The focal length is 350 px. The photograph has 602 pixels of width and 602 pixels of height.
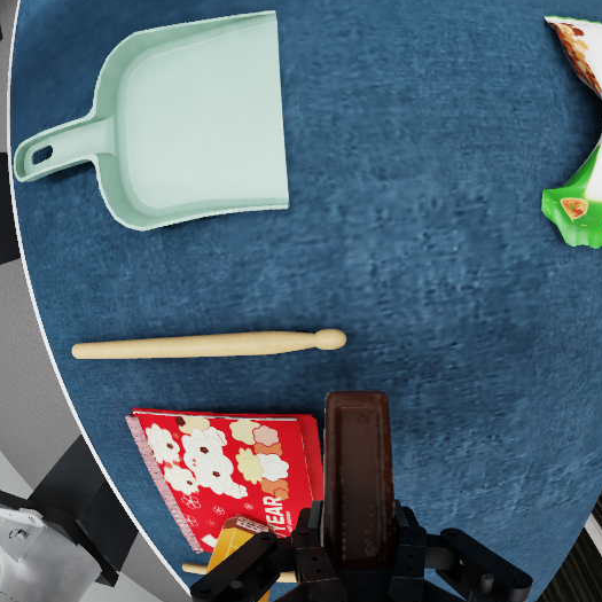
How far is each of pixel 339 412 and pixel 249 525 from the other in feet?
0.659

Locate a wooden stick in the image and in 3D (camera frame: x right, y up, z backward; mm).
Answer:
[178,349], at (-91, -34, -249)

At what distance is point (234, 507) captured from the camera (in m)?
0.303

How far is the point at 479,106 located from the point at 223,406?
11.83 inches

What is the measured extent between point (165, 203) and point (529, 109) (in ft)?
0.876

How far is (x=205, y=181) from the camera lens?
8.88 inches

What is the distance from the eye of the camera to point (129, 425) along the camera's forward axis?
28.4cm

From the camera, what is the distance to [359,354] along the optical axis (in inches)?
10.01

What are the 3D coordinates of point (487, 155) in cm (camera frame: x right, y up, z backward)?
(12.4, 10.2, -20.3)

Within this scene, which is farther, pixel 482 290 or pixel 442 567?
pixel 482 290

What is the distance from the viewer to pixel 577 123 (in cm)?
18.4

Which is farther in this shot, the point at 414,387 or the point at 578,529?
the point at 578,529

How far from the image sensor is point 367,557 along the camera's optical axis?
0.456ft

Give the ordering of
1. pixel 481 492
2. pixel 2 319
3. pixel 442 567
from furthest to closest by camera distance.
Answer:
pixel 2 319
pixel 481 492
pixel 442 567

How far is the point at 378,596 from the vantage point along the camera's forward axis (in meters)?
0.094

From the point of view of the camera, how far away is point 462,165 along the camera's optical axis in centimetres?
20.8

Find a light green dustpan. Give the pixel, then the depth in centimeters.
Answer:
[218, 138], 21.6 centimeters

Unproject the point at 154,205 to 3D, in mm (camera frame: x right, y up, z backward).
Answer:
(-106, 69, -233)

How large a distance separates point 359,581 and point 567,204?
10.14 inches
